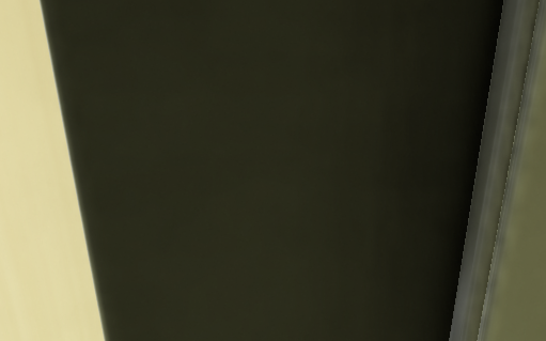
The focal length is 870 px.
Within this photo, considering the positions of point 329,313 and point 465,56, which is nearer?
point 465,56

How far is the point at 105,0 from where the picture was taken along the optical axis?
0.516 feet

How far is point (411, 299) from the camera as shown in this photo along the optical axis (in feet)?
0.662

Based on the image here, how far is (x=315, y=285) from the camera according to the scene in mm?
198

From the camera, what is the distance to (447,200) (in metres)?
0.187

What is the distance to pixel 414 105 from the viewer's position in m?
0.174

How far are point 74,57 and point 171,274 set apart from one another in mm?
56

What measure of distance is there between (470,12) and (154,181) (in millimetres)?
71

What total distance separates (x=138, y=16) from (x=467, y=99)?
0.067 metres

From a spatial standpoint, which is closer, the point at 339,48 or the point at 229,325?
the point at 339,48

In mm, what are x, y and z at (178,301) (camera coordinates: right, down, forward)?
(-21, 30, 198)

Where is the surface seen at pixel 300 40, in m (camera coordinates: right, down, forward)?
(0.005, -0.025, 0.164)

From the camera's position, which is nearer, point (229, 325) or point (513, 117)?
point (513, 117)

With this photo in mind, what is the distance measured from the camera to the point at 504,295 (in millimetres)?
172

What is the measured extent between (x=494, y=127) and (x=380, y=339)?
65 mm

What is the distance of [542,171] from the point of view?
157 millimetres

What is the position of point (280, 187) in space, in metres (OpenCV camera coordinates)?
(0.002, 0.004, 0.182)

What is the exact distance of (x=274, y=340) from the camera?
0.676 ft

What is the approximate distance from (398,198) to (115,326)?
0.234 feet

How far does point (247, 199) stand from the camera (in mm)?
184
